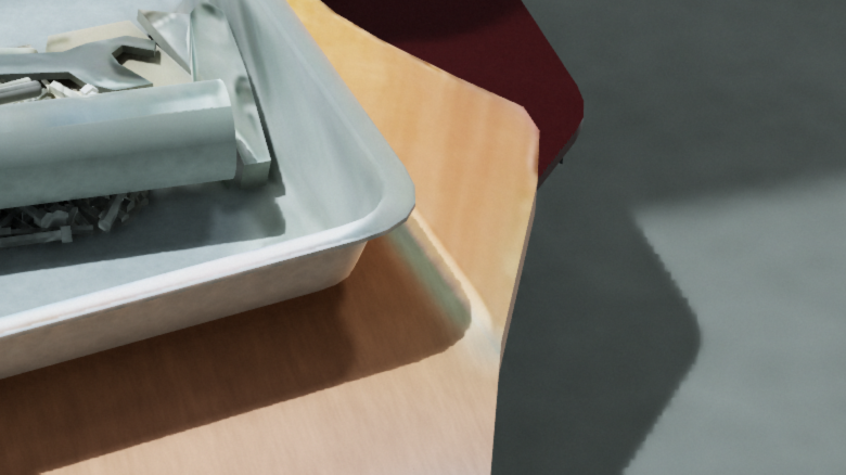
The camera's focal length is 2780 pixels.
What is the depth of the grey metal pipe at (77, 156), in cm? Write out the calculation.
Physical size ≈ 4.0 cm
Edges: (70, 96), (82, 198)
Size in the image = √((82 - 70)² + (198 - 96)²) = 103 px
Distance from the camera = focal length × physical size / size in the image = 2780 × 4.0 / 103 = 108.0 cm
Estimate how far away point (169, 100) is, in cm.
107.8
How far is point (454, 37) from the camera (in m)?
2.044
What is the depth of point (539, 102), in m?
1.981
